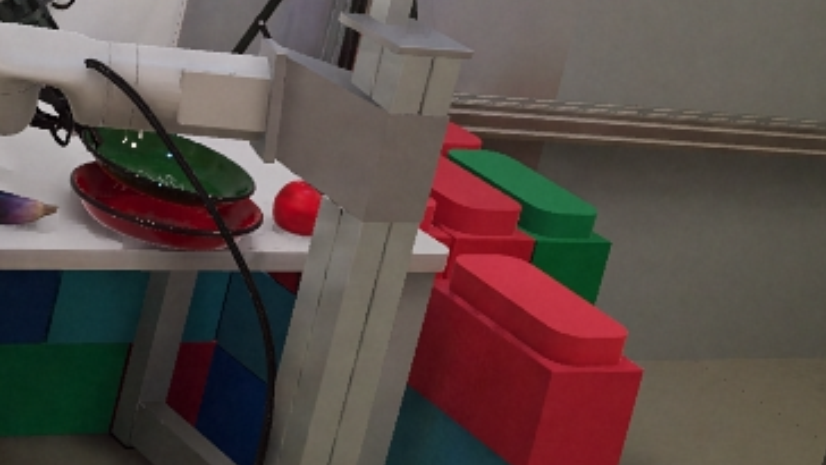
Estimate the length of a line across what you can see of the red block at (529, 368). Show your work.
Real size ≈ 23.5 cm
Endpoints: (481, 440), (578, 296)
Apparent size = sqrt((578 - 481)^2 + (440 - 296)^2) = 174 px
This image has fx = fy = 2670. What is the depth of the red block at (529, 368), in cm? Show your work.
Distance = focal length * real size / apparent size = 2670 * 23.5 / 174 = 360.6 cm
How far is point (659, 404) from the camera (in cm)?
477.5
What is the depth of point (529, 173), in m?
4.195
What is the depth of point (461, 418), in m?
3.591
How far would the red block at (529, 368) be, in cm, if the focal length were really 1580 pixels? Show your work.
Distance = focal length * real size / apparent size = 1580 * 23.5 / 174 = 213.4 cm
